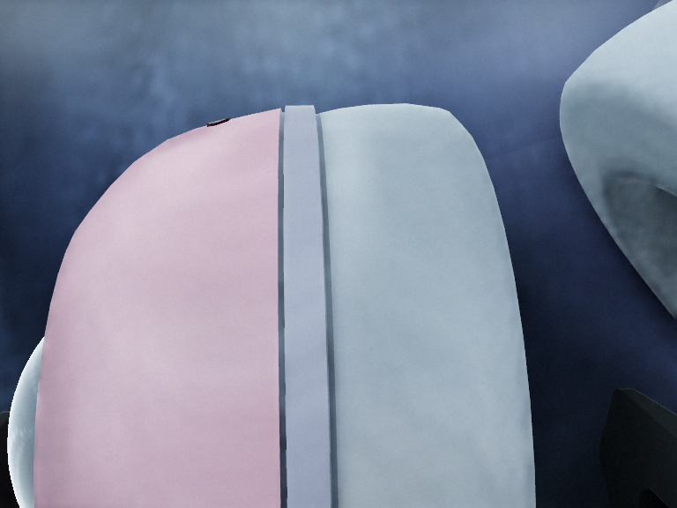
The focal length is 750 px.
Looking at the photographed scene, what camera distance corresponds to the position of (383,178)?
3.14 inches

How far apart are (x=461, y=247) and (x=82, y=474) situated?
0.140 ft

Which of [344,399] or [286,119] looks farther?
[286,119]

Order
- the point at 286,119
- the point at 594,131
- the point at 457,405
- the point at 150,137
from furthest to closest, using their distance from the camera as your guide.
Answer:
the point at 150,137, the point at 594,131, the point at 286,119, the point at 457,405

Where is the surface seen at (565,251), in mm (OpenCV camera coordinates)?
(46, 0, 154)

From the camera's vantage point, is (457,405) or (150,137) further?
(150,137)

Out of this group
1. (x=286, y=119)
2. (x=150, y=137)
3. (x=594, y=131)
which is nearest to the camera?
(x=286, y=119)

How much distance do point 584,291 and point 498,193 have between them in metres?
0.027

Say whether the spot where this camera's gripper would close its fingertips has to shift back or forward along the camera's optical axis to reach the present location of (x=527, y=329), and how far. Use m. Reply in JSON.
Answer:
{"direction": "forward", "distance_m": 0.037}

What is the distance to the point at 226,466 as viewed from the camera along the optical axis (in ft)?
0.222

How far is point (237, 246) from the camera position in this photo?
0.246 ft

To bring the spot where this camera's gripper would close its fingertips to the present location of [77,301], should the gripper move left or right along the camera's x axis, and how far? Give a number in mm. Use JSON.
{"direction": "left", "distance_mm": 25}

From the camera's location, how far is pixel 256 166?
0.270 ft

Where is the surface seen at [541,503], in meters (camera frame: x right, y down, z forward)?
(0.041, 0.051, 0.154)

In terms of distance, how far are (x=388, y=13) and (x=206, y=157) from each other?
81 mm

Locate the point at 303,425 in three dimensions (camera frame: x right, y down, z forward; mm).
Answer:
(-3, 15, 67)

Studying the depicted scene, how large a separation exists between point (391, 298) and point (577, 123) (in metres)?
0.063

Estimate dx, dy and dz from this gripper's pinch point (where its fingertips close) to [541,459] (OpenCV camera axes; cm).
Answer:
(4.4, 1.4, 3.7)

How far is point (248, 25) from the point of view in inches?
5.99

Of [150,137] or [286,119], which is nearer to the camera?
[286,119]

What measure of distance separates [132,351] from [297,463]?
0.019m

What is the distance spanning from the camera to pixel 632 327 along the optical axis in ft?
0.508

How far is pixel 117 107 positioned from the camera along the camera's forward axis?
0.497 feet

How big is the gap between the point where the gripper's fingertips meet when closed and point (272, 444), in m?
0.051

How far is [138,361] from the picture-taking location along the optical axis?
0.235 ft

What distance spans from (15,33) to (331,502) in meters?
0.125

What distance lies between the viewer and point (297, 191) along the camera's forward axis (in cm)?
7.8
